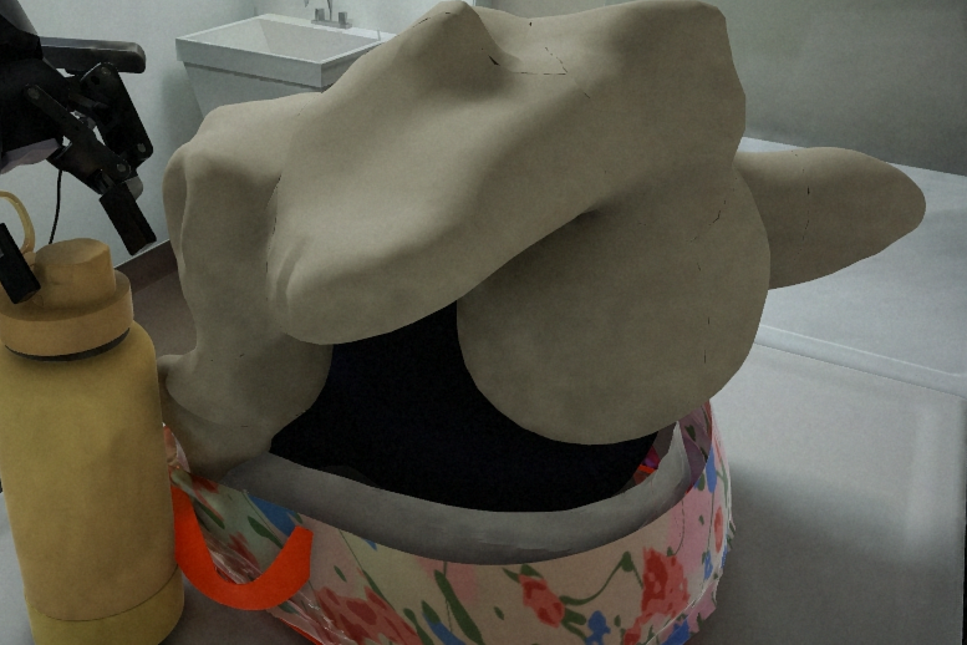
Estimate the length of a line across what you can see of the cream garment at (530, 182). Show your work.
True size ≈ 21.9 cm
Opposite edges: (514, 14), (556, 440)
Size in pixels = √((556 − 514)² + (440 − 14)²) = 428 px
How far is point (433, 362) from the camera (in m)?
0.547
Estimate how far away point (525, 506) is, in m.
0.528
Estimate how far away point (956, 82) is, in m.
1.407
